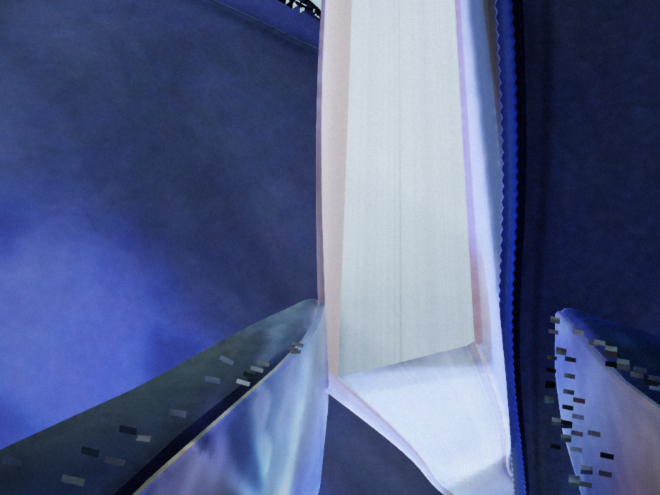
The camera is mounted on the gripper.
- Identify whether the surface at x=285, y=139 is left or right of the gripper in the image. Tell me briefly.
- Left, that's it.
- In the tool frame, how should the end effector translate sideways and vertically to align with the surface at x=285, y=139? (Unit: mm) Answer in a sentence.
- Move the gripper 62 mm to the left and 61 mm down.
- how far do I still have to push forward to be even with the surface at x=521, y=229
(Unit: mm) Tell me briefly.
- About 40 mm along the axis.
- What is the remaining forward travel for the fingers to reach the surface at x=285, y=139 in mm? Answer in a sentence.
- It's 255 mm.
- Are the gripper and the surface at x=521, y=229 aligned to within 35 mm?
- Yes
